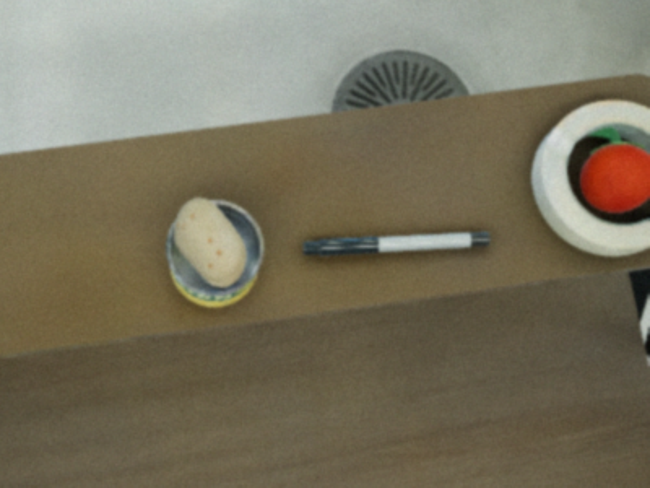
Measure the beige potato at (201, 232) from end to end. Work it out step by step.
Real size ≈ 5.8 cm
Edges: (180, 209), (240, 275)
Apparent size = √((240 - 180)² + (275 - 209)²) = 89 px
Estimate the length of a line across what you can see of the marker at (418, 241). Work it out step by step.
Real size ≈ 8.2 cm
Edges: (378, 244), (490, 238)
Apparent size = √((490 - 378)² + (244 - 238)²) = 112 px
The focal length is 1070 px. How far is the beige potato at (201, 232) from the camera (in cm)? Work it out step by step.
Distance = focal length · real size / apparent size = 1070 · 5.8 / 89 = 69.7 cm
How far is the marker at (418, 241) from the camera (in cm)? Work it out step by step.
Distance = focal length · real size / apparent size = 1070 · 8.2 / 112 = 78.3 cm
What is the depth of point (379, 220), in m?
0.786
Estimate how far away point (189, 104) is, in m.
1.678
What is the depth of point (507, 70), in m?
1.713
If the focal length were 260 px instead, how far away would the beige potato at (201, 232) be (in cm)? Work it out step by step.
Distance = focal length · real size / apparent size = 260 · 5.8 / 89 = 16.9 cm
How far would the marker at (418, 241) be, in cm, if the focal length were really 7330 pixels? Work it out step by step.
Distance = focal length · real size / apparent size = 7330 · 8.2 / 112 = 536.7 cm
